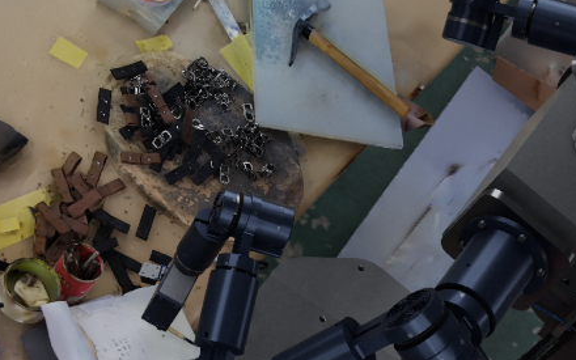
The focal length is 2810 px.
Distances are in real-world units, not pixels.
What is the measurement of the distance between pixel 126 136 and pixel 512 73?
1.489 m

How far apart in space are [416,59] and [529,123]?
1.936ft

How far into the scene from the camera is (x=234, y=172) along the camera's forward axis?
446.8 centimetres

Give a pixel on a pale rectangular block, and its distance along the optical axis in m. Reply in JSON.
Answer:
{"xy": [142, 12], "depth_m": 4.523}

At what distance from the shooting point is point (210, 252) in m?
4.041

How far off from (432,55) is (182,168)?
587 mm

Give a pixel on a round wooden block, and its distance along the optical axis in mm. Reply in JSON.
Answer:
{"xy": [185, 198], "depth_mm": 4400}

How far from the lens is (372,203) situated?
5484 millimetres

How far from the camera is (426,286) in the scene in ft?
17.695

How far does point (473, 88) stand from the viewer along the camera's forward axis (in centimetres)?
570.7

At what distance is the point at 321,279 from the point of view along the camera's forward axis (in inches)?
189.50

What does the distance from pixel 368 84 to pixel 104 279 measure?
24.49 inches

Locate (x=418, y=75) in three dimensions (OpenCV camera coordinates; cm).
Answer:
(22.0, -17.7, 475.2)

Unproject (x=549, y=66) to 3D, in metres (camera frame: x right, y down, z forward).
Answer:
(0.532, -0.232, 5.722)

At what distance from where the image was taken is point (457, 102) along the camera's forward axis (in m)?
5.669

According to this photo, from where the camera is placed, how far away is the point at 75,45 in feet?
14.694
